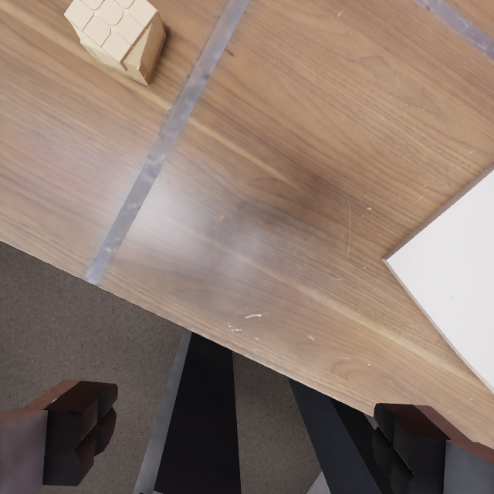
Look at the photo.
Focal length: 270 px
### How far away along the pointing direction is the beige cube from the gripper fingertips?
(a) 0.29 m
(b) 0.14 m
(b) 0.14 m

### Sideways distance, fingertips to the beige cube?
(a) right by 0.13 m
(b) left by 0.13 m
(b) left by 0.13 m

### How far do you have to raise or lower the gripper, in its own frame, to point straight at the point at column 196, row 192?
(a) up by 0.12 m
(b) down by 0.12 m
(a) up by 0.12 m

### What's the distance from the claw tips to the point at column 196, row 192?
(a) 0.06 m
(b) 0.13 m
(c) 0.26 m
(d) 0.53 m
(c) 0.26 m

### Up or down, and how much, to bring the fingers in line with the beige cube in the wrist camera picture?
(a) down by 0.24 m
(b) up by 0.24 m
(b) up by 0.24 m

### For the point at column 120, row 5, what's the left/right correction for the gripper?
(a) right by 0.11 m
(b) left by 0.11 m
(b) left by 0.11 m

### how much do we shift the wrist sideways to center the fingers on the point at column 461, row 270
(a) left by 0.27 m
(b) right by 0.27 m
(b) right by 0.27 m

